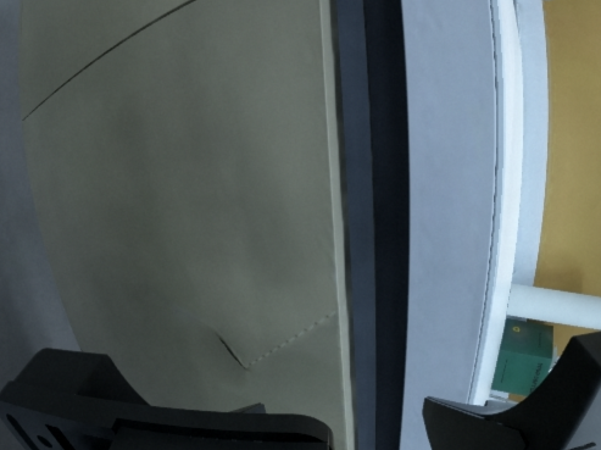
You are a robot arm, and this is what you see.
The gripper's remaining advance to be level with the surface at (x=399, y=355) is 104 mm.
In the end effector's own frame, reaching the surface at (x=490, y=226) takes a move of 61 mm to the right, 80 mm up and 23 mm forward.
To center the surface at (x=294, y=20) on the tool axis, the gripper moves 25 mm to the left and 172 mm up.
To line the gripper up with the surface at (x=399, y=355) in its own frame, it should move 46 mm to the right and 60 mm down.
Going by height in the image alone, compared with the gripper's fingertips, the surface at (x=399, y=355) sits higher.
